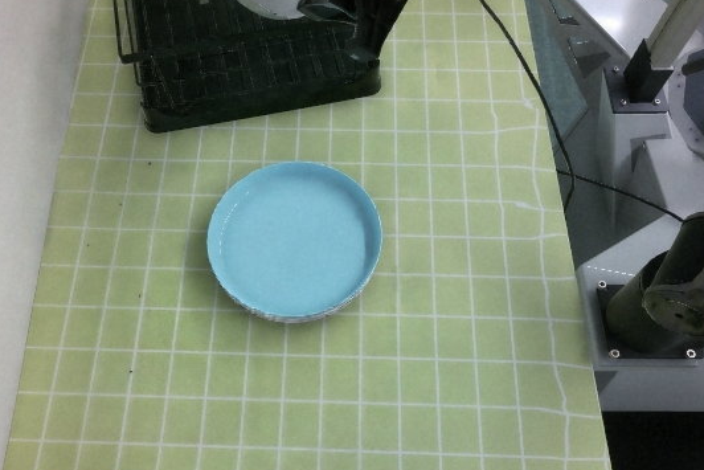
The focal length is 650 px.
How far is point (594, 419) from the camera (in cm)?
64.6
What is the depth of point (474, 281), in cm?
70.8
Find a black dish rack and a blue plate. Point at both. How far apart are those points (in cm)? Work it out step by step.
Black dish rack: at (163, 52), depth ≈ 68.4 cm
Blue plate: at (324, 238), depth ≈ 70.5 cm
Difference across the image ≈ 25.8 cm
Depth difference = 70.5 - 68.4 = 2.1 cm
Total distance = √(difference across the image² + depth difference²) = √(25.8² + 2.1²) = 25.9 cm
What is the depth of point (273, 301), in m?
0.678
